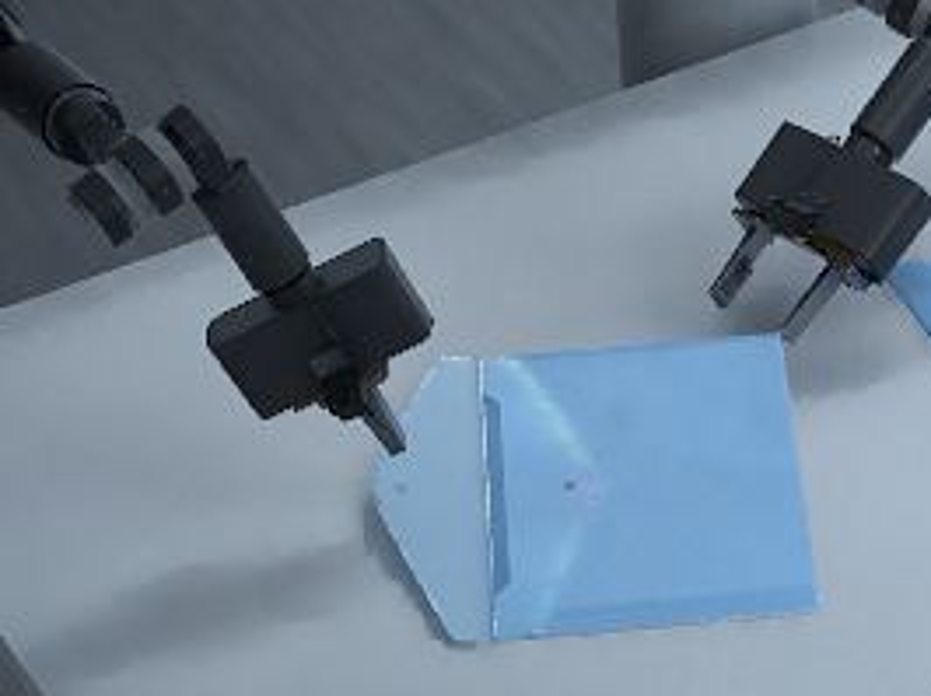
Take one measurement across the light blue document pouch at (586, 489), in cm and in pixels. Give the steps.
Real span ≈ 31.8 cm
Opposite edges: (378, 508), (801, 471)
Apparent span = √((801 − 378)² + (508 − 471)²) = 425 px
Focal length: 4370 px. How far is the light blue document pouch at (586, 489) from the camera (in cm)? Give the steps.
Distance from the camera = focal length × real span / apparent span = 4370 × 31.8 / 425 = 327.0 cm
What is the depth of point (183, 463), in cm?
332.9
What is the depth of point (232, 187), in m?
3.10
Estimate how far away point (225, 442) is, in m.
3.35
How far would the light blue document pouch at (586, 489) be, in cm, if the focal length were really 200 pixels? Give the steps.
Distance from the camera = focal length × real span / apparent span = 200 × 31.8 / 425 = 15.0 cm
